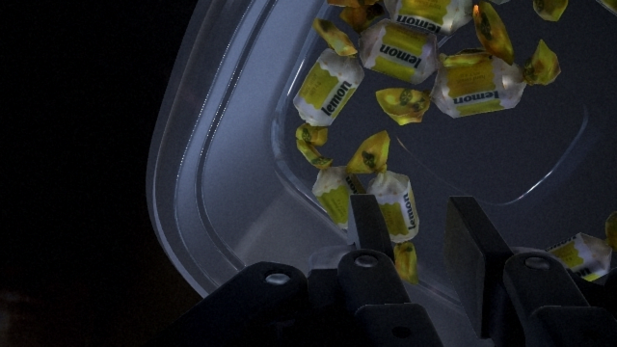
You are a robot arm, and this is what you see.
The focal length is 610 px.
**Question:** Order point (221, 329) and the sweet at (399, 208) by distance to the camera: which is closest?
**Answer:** Point (221, 329) sits closer.

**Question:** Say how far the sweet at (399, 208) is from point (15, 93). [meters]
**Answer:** Looks like 0.164 meters.

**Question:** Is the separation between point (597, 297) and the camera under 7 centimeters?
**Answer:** no

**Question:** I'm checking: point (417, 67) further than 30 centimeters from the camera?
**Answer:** no

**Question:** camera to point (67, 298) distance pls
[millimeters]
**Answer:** Around 261 millimeters.

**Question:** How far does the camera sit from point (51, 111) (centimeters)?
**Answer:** It's about 24.9 centimeters away.

